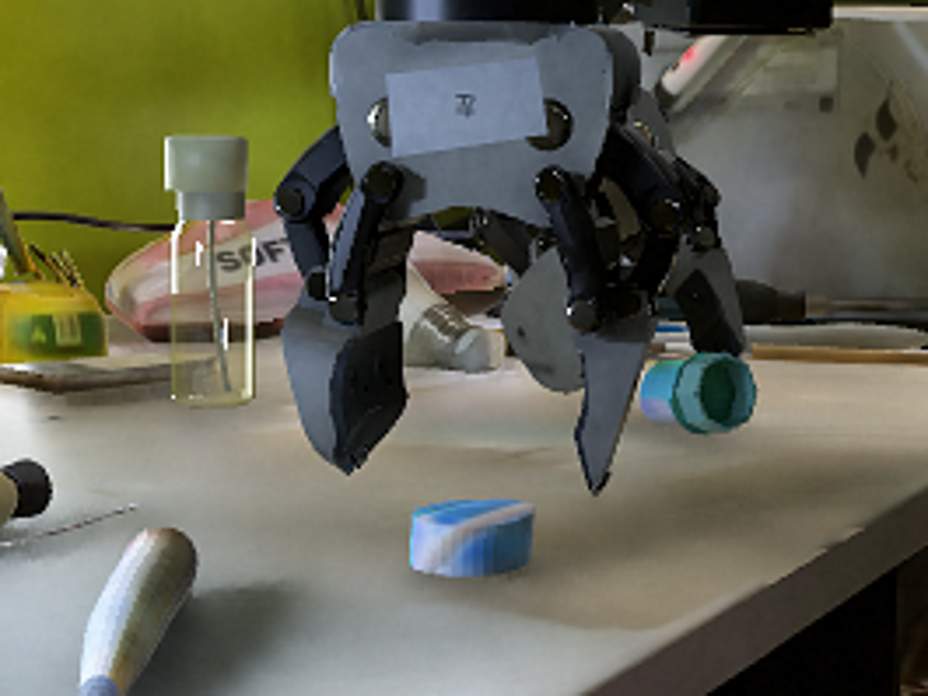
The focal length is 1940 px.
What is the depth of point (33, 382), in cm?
75.7
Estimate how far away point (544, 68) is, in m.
0.473
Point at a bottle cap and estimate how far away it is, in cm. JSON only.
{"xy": [208, 162], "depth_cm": 70.8}
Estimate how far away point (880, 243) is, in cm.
100.1
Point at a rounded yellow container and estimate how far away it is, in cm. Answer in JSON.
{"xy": [29, 323], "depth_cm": 80.0}
